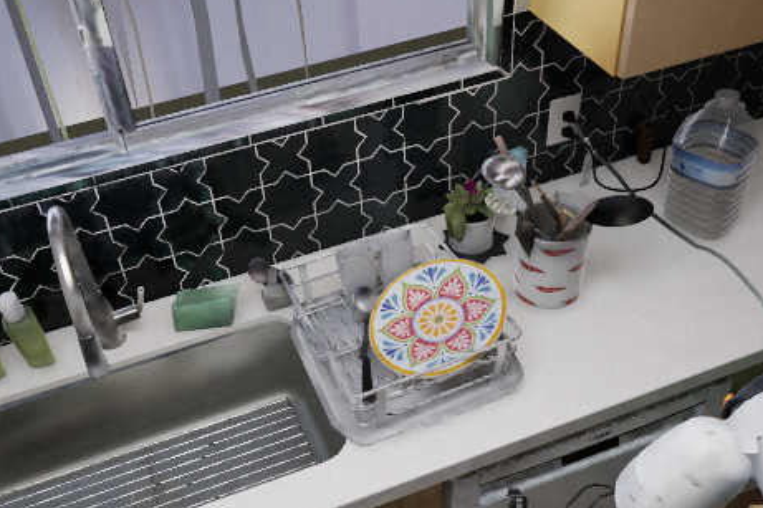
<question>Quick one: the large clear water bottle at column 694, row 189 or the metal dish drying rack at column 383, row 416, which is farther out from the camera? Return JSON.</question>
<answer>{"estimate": "large clear water bottle"}</answer>
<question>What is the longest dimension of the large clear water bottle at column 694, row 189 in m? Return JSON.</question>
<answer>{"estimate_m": 0.27}</answer>
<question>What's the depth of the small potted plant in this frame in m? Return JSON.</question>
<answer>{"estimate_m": 1.69}</answer>
